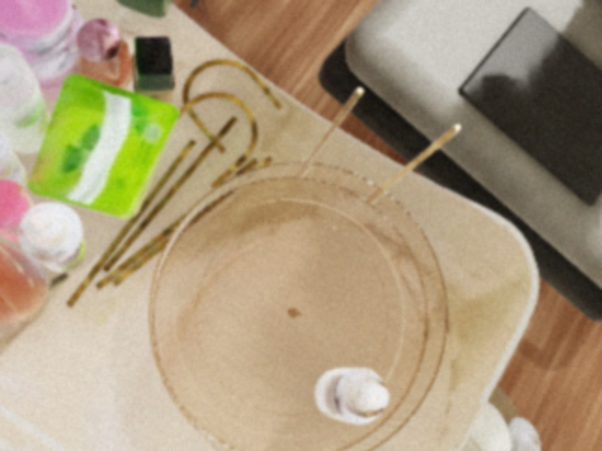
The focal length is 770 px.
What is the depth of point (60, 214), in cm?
52.3
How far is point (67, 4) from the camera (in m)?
0.58
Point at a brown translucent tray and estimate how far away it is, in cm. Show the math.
Position in the image: (361, 284)
Edges: (219, 184), (377, 447)
Size in pixels = √((377 − 219)² + (447 − 184)²) = 307 px
Real size ≈ 25.0 cm
Depth = focal length × real size / size in pixels = 770 × 25.0 / 307 = 62.7 cm
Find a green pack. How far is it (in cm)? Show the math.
Position in the image: (97, 130)
Edges: (83, 207), (124, 89)
Size in pixels = √((124 − 83)² + (207 − 89)²) = 125 px
Real size ≈ 9.6 cm
Depth = focal length × real size / size in pixels = 770 × 9.6 / 125 = 59.1 cm
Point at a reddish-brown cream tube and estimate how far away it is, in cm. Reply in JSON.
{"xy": [10, 286], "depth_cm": 48.7}
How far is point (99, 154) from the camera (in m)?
0.57
